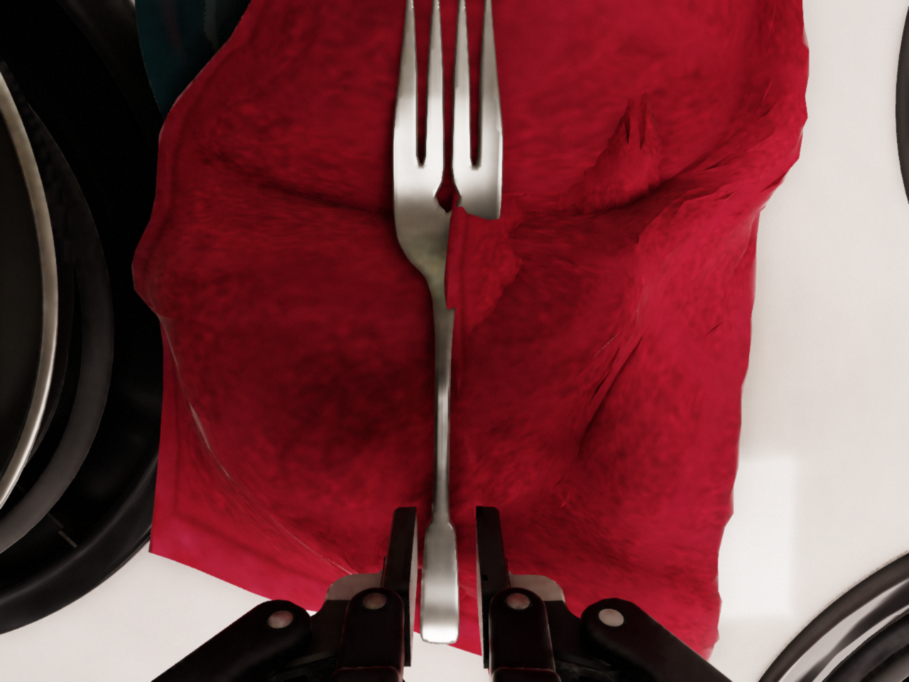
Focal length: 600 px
* **the fork located at <427, 240> left/right from fingers:** Left: 0.6 centimetres.
* **pixel <83, 402> L-R distance from jaws:** Left: 10.7 centimetres.
* **measured fingertip distance to pixel <412, 423>:** 3.4 centimetres.
* **forward end effector travel left to pixel <140, 307>:** 3.4 centimetres.
* **side offset from the jaws to pixel <140, 307>:** Left: 9.7 centimetres.
* **the fork located at <427, 240> forward offset from fingertips along the tool axis:** 0.8 centimetres.
